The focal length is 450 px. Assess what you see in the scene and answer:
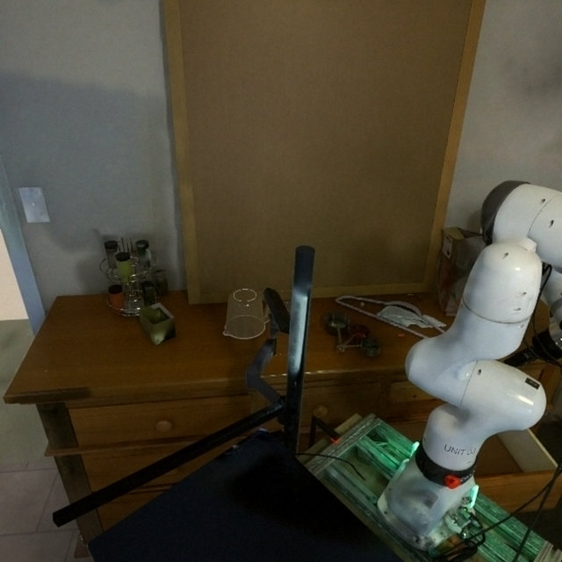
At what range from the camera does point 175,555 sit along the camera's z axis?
0.77 m

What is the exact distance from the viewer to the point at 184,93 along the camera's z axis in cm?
129.2

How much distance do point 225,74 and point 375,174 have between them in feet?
1.83

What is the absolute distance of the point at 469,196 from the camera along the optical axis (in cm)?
166.5

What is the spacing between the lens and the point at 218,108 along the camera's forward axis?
132.4 cm

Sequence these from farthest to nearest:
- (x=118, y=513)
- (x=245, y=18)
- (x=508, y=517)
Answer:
(x=118, y=513)
(x=245, y=18)
(x=508, y=517)

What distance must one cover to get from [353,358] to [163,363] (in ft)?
1.85

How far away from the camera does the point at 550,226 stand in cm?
68.7

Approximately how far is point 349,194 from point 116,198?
30.16 inches

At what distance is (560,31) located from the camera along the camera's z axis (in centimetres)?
141.6

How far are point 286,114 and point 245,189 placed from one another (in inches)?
10.17

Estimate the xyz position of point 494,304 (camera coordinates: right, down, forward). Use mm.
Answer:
(338, 37, 716)

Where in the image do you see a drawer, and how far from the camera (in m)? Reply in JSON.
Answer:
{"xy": [111, 418], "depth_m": 1.344}

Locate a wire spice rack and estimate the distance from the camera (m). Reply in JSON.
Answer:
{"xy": [132, 307], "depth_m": 1.560}

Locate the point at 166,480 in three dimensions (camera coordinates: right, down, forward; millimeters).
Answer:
(-385, 671, 1523)

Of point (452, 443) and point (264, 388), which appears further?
point (264, 388)

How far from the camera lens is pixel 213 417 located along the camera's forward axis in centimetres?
140.0

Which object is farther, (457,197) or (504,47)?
(457,197)

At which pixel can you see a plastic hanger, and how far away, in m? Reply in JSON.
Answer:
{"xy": [438, 328], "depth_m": 1.497}

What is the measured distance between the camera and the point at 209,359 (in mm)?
1347

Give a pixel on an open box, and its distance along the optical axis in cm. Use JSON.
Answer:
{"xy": [158, 327], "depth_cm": 137.7}
